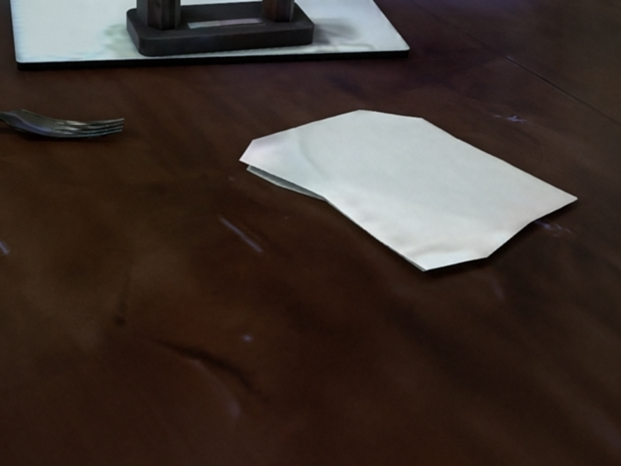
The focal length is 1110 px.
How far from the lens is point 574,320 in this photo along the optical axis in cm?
60.0

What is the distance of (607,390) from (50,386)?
0.895ft

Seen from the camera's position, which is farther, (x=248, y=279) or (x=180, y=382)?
(x=248, y=279)

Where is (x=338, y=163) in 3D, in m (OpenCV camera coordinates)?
(0.018, -0.045, 0.710)

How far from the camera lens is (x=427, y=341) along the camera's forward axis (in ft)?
1.88

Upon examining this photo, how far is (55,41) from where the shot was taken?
82.7cm

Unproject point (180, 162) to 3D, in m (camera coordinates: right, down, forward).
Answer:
(-0.083, -0.045, 0.707)

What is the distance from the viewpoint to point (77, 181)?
678mm

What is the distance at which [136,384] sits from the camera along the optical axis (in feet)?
1.74

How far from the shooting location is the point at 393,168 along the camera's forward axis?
0.71 m

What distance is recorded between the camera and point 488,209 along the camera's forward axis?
0.68 meters

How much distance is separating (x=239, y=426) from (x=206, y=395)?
2.6 centimetres

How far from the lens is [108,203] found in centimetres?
66.0

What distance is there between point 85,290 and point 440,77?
1.214 feet

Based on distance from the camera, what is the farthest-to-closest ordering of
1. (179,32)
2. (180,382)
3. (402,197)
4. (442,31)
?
(442,31) > (179,32) > (402,197) > (180,382)

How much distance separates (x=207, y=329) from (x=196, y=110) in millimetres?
243

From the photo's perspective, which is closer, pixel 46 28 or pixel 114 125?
pixel 114 125
